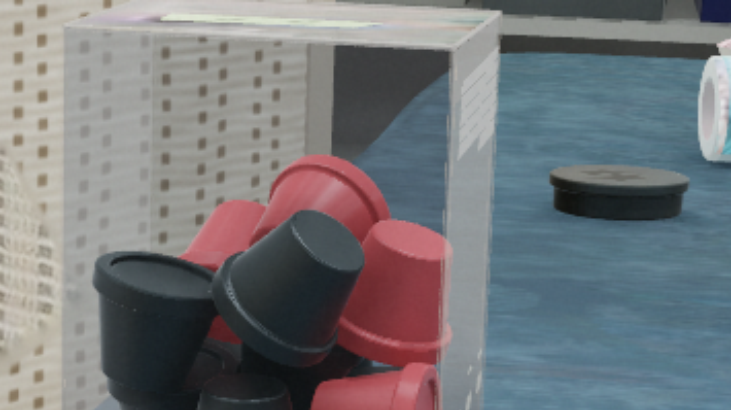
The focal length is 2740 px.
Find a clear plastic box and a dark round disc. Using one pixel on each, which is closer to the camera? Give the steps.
Clear plastic box: pixel (353, 186), depth ≈ 57.8 cm
Dark round disc: pixel (645, 186), depth ≈ 101.4 cm
Compare the depths: 57.8 < 101.4
Answer: clear plastic box
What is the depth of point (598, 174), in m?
1.039
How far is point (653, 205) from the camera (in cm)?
101.9
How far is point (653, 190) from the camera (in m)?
1.015
